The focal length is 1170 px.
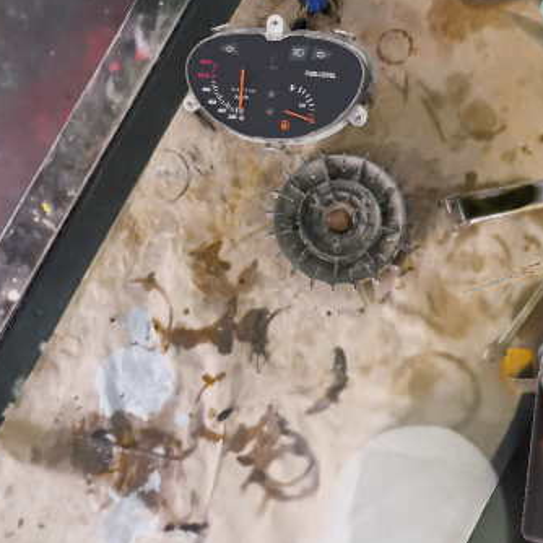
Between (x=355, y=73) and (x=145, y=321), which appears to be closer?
(x=355, y=73)

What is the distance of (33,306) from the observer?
3.857 feet

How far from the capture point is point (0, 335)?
1.175 meters

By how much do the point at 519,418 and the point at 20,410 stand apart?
1.626 feet

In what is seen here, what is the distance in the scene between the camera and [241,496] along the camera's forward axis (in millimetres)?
1159

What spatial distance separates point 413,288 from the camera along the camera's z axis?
1.170 m

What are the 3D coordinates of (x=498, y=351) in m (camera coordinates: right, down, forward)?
(0.226, 0.080, 1.155)

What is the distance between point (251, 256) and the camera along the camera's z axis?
1180 mm

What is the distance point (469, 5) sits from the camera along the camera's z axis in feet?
3.834

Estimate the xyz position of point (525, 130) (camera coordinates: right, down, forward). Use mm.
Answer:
(256, -142, 1170)

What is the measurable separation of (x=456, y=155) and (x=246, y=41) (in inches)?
9.48

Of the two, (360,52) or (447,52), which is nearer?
(360,52)

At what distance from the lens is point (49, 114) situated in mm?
2002

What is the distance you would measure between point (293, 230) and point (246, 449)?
22.4 centimetres

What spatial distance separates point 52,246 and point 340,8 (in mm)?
379

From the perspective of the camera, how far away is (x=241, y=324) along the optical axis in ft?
3.850
